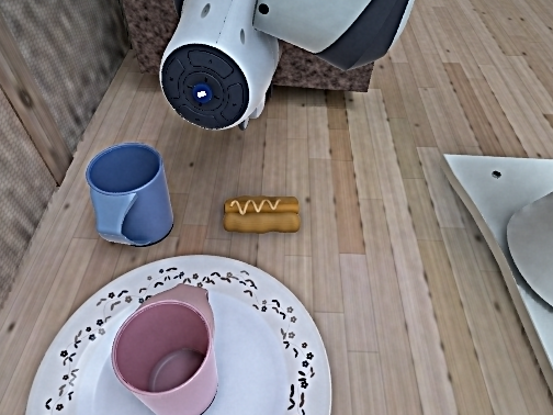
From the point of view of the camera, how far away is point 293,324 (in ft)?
1.308

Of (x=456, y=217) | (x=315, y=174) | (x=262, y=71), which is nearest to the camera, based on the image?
(x=262, y=71)

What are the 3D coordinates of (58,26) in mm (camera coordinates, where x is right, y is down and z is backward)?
(-289, -239, -529)

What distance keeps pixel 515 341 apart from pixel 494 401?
0.235ft

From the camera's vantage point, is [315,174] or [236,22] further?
[315,174]

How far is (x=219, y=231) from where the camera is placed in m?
0.499

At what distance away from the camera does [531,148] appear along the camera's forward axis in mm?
614

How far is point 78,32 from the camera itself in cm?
57.9

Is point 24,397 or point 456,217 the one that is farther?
point 456,217

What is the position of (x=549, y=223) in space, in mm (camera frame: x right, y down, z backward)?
(286, 17, -420)

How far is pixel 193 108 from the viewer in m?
0.312

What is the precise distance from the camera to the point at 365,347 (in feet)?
1.332

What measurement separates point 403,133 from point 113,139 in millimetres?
450

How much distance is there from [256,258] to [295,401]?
0.556ft

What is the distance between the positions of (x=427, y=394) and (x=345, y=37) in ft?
1.076

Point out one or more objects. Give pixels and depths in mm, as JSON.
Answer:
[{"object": "hot dog toy", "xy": [235, 210], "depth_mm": 491}, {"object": "blue mug", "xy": [133, 220], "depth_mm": 436}, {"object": "pink mug", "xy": [151, 337], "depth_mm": 345}]

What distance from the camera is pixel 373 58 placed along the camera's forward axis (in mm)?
322

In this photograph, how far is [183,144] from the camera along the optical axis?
60.5 centimetres
